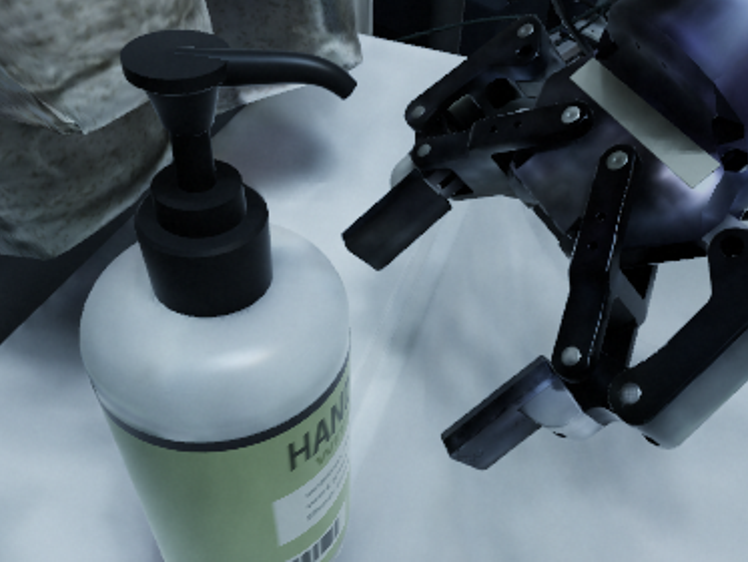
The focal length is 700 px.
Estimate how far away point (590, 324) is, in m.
0.183
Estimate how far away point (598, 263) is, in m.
0.184
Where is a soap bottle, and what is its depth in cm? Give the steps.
Position in the image: (271, 378)
Edges: (94, 392), (350, 392)
Size in pixels = 350 - 94 = 256 px
Actual size: about 6.2 cm
Distance = focal length * actual size / size in pixels = 700 * 6.2 / 256 = 17.0 cm
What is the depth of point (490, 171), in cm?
23.9
